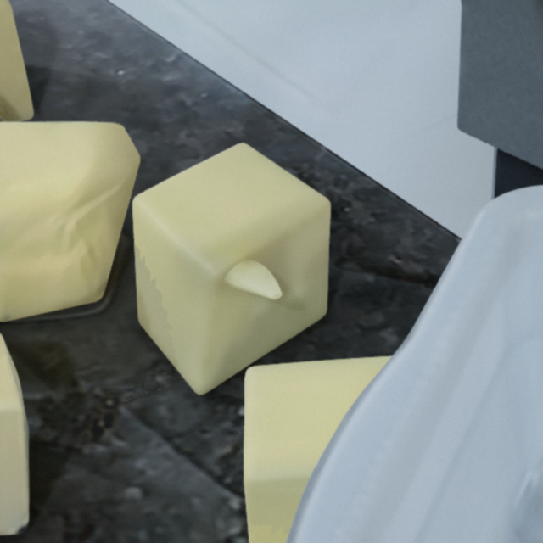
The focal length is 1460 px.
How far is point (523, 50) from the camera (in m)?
1.03
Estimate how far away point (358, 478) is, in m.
0.48
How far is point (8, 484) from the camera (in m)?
0.64
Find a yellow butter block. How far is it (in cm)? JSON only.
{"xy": [232, 284], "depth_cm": 68.4}
